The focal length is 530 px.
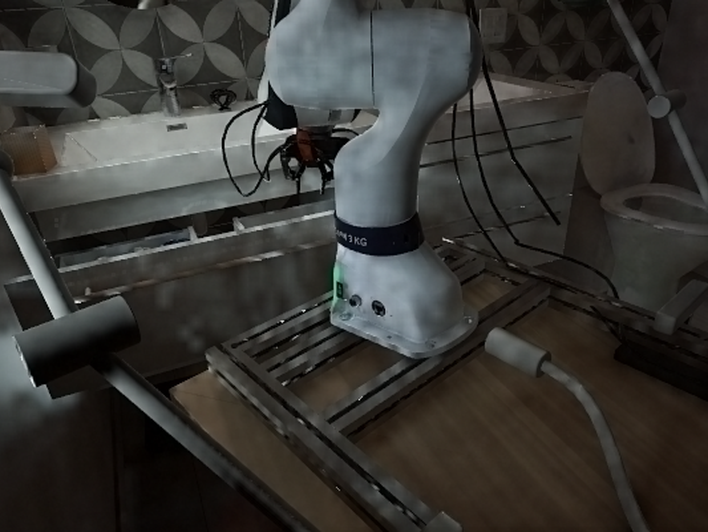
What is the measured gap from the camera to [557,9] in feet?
6.407

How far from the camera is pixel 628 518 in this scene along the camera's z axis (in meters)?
0.490

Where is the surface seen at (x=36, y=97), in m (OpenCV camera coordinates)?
(-0.226, -0.120, 0.374)

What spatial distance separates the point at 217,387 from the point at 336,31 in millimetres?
464

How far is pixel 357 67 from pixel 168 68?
1042 millimetres

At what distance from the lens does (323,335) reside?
2.390 feet

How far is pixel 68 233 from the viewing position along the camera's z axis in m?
1.138

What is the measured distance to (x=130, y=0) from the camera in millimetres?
1392

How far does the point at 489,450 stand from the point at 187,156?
34.59 inches

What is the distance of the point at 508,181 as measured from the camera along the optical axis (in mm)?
1551

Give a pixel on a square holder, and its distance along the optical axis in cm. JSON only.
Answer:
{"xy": [31, 157], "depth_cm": 104.6}

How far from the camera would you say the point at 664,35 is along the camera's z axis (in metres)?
2.215

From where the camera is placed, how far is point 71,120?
4.805ft

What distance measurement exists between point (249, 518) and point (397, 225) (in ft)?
3.351

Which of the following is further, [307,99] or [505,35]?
[505,35]

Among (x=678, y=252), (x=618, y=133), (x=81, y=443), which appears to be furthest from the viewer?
(x=618, y=133)

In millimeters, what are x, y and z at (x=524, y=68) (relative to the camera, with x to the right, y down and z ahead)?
(645, -748, 2001)

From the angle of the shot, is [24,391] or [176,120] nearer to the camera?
[24,391]
